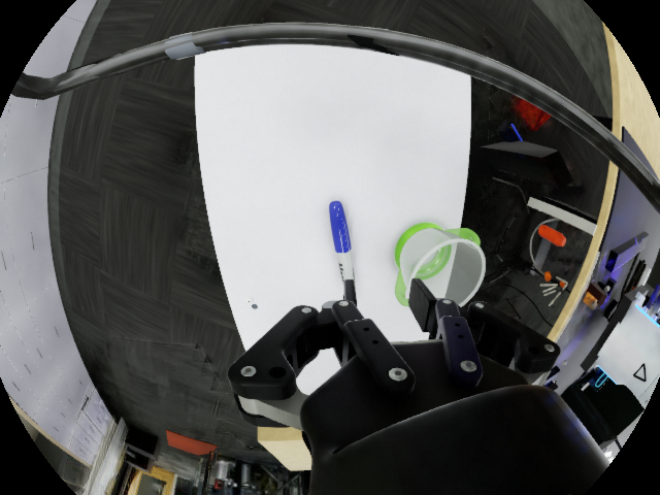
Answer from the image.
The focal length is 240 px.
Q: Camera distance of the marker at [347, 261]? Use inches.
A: about 10.3in
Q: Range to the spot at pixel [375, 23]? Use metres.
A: about 0.622m
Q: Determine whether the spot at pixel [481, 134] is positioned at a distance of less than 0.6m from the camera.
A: no
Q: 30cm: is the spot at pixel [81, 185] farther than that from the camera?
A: yes
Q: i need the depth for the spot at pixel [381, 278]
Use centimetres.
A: about 29.5cm
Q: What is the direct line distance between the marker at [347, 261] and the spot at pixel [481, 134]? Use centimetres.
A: about 97.8cm
